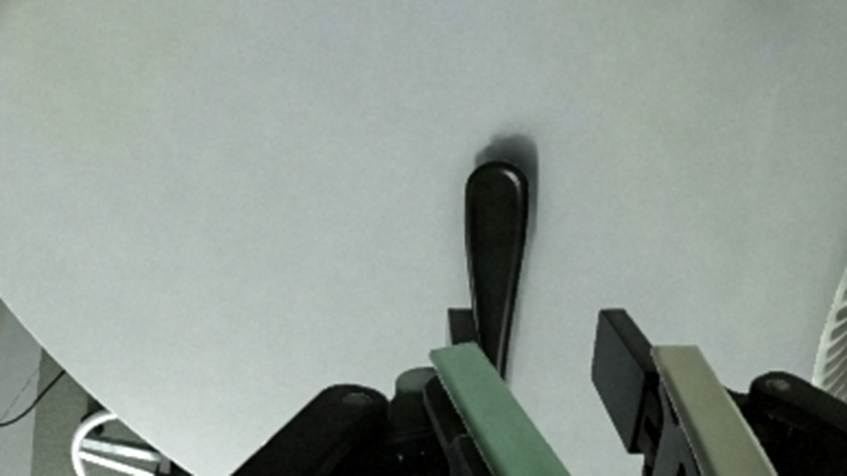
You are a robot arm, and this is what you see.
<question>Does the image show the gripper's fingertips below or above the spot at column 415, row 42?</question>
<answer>below</answer>
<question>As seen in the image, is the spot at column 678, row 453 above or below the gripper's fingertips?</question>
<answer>below</answer>
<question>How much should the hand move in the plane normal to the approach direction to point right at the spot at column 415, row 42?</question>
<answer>left 3.1 cm; up 7.7 cm</answer>
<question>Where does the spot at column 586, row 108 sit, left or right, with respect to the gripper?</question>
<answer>right</answer>
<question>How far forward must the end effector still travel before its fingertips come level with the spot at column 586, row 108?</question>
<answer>4.5 cm</answer>
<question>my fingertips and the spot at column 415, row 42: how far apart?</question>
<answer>9.3 cm</answer>
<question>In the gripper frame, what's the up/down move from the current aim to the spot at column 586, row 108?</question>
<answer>up 5.7 cm</answer>
